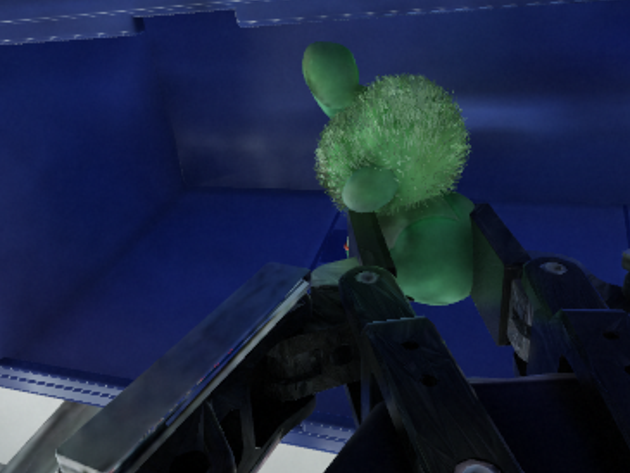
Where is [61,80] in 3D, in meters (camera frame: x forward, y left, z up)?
(0.236, 0.101, 0.062)

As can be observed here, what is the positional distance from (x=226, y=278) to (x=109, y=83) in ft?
0.330

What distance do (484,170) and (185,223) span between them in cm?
14.0

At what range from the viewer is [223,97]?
28.4 centimetres

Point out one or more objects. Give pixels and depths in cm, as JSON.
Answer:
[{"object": "green toy", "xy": [428, 240], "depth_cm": 15.6}]

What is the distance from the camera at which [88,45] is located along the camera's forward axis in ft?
0.812

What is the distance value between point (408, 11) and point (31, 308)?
0.617 ft

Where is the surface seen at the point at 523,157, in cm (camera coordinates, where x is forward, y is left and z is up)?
(25.5, -8.7, 3.3)

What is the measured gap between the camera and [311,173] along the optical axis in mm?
289

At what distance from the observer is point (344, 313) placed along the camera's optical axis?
0.408 ft

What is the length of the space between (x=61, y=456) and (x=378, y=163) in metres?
0.101

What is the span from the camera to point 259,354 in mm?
108

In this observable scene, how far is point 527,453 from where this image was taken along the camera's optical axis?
8.5 centimetres

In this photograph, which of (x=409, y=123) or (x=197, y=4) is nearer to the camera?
(x=197, y=4)

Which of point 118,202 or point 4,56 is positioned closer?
point 4,56

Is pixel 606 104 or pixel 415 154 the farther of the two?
pixel 606 104

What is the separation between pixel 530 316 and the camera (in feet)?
0.419

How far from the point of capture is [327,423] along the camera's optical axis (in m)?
0.178
